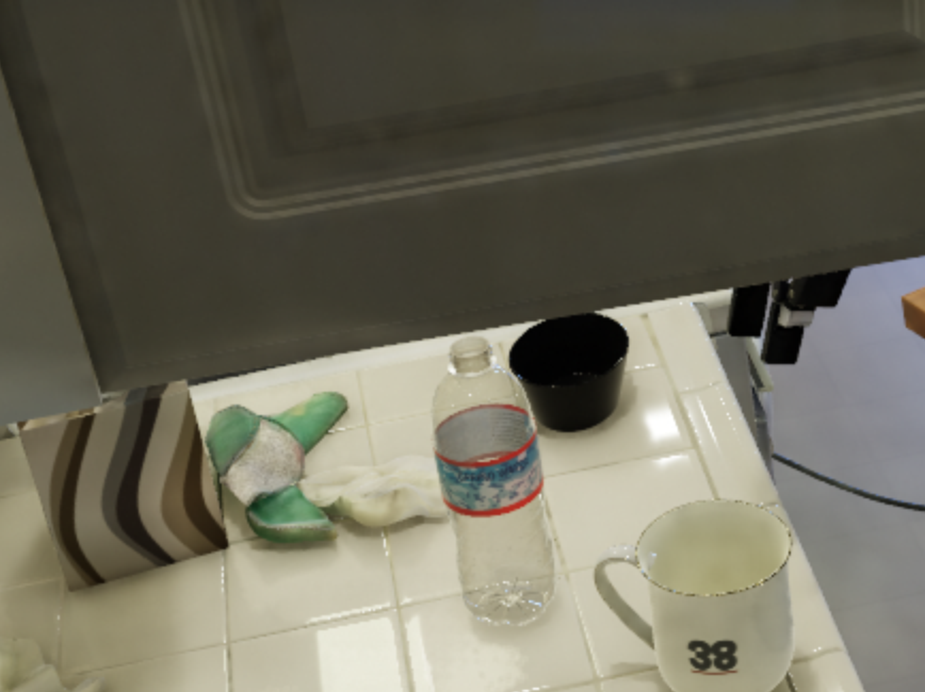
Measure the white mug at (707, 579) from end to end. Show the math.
True span ≈ 11.7 cm
Endpoints: (660, 517), (781, 677)
Span in pixels = sqrt((781 - 660)^2 + (677 - 517)^2) = 201 px
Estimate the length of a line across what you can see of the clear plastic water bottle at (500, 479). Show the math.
True span ≈ 6.2 cm
Endpoints: (441, 488), (543, 474)
Span in pixels = sqrt((543 - 441)^2 + (488 - 474)^2) = 103 px
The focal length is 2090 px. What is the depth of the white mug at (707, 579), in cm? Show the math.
Depth = focal length * true span / span in pixels = 2090 * 11.7 / 201 = 121.7 cm
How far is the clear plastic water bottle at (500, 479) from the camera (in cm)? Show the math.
Depth = focal length * true span / span in pixels = 2090 * 6.2 / 103 = 125.8 cm
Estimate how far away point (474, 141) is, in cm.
68.5
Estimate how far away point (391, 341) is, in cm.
72.5
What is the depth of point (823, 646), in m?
1.264
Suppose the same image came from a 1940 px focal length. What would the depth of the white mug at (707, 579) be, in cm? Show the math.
Depth = focal length * true span / span in pixels = 1940 * 11.7 / 201 = 112.9 cm
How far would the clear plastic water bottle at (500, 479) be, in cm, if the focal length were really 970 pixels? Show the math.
Depth = focal length * true span / span in pixels = 970 * 6.2 / 103 = 58.4 cm
